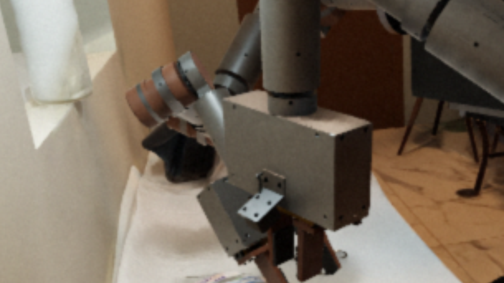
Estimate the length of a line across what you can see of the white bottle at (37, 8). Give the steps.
Actual span ≈ 7.4 cm
Edge pixels: (13, 15), (72, 0)
Span in the image = sqrt((72 - 13)^2 + (15 - 0)^2) = 61 px
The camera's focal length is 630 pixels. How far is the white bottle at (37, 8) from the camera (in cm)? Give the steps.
Depth = focal length * actual span / span in the image = 630 * 7.4 / 61 = 76.4 cm
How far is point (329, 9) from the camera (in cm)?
123.6
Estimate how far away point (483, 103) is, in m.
0.957
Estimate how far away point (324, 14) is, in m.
1.242
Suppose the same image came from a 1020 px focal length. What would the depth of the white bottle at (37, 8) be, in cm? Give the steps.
Depth = focal length * actual span / span in the image = 1020 * 7.4 / 61 = 123.7 cm
